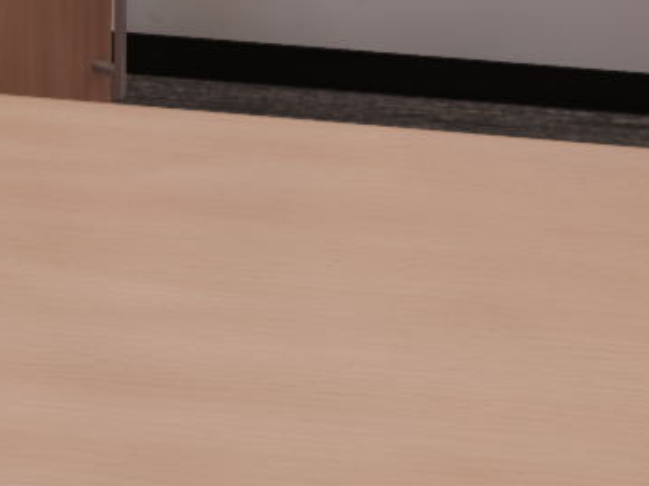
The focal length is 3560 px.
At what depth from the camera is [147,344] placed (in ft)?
7.079

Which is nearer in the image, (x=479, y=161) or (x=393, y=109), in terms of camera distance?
(x=479, y=161)

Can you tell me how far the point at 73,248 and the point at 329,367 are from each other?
19.3 centimetres

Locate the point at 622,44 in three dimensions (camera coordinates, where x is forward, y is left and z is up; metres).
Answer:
(3.811, -0.319, 0.213)

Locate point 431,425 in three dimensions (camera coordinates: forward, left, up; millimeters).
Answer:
(2110, -63, -108)

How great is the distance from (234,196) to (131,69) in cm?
161.8

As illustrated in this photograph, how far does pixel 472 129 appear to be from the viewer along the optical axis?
3.828 meters

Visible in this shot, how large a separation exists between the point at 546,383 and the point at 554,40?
170.2cm

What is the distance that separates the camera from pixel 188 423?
6.897 feet

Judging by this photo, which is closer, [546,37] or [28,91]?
[28,91]

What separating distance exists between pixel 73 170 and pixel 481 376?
320mm

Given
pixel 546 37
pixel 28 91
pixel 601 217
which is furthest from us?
pixel 546 37

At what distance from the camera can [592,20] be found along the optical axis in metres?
3.796

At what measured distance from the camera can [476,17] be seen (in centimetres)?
380.5

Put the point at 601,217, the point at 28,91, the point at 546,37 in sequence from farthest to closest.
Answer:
1. the point at 546,37
2. the point at 28,91
3. the point at 601,217

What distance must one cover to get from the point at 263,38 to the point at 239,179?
1.565 meters

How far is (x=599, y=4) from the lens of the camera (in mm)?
3782

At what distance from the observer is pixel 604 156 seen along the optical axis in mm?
2325

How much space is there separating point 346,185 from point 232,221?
0.274 ft

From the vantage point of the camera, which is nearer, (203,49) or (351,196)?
(351,196)

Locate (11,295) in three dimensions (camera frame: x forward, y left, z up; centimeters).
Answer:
(218.9, 19.3, -3.2)

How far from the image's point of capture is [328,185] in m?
2.289

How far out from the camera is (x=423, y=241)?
224.7 cm
